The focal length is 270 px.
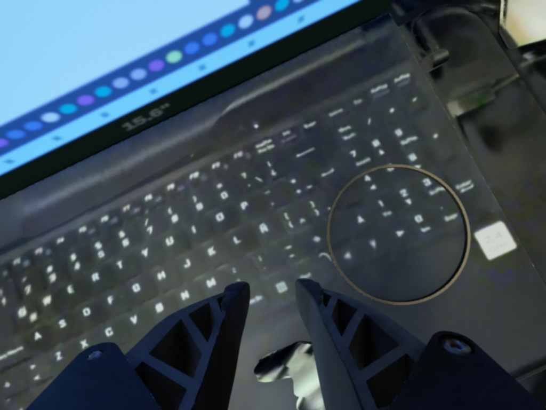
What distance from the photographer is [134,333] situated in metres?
0.180

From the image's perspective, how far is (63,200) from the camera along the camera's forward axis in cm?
19.2

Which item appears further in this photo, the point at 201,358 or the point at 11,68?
the point at 11,68

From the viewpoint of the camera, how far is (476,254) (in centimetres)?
17.0

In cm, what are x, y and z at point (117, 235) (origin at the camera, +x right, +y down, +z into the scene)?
(-10.6, 2.1, 18.7)

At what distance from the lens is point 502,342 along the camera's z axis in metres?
0.165

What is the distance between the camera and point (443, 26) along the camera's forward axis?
7.78 inches

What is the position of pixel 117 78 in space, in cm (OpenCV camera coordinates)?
(-8.5, -6.9, 14.9)

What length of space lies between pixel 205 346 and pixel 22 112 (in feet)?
0.532

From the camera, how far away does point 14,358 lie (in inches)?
7.23

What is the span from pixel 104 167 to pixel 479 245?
252 millimetres

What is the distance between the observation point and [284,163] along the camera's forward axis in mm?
184

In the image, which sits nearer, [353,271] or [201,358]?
[201,358]

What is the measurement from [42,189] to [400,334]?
235mm

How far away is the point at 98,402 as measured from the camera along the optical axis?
4.3 centimetres

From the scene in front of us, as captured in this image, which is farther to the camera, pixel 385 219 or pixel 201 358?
pixel 385 219

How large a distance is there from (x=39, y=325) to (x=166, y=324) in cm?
17.5

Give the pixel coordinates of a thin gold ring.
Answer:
(453, 278)
